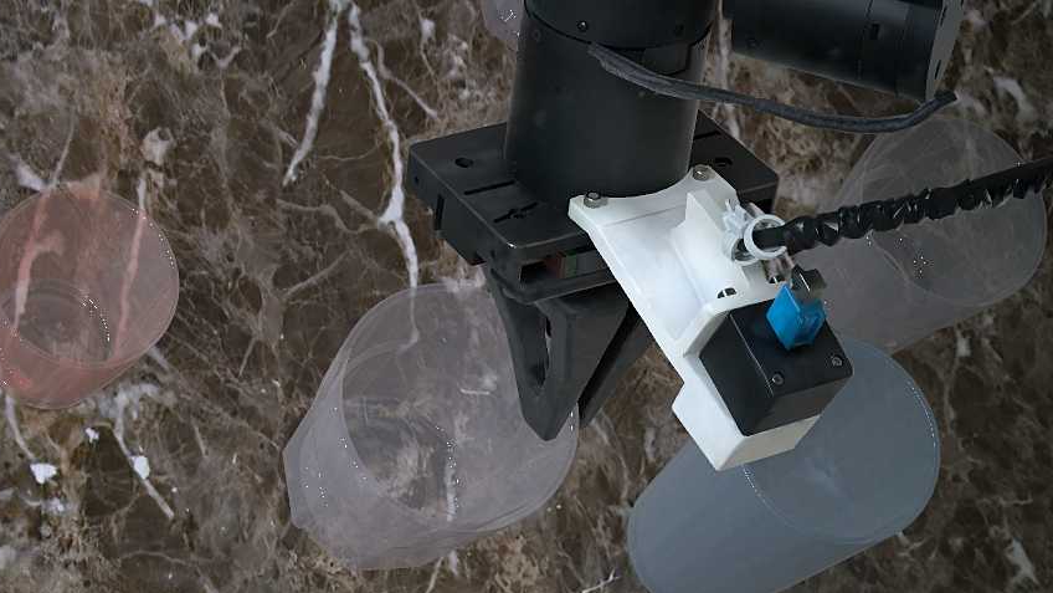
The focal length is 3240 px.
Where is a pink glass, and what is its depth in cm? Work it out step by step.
Location: (72, 249)
Endpoints: (79, 186), (79, 402)
Apparent size = 402 - 186 = 216 px
Real size ≈ 8.5 cm
Distance = focal length · real size / apparent size = 3240 · 8.5 / 216 = 127.5 cm
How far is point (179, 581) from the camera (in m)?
1.274
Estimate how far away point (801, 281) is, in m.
0.921
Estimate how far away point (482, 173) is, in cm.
99.7
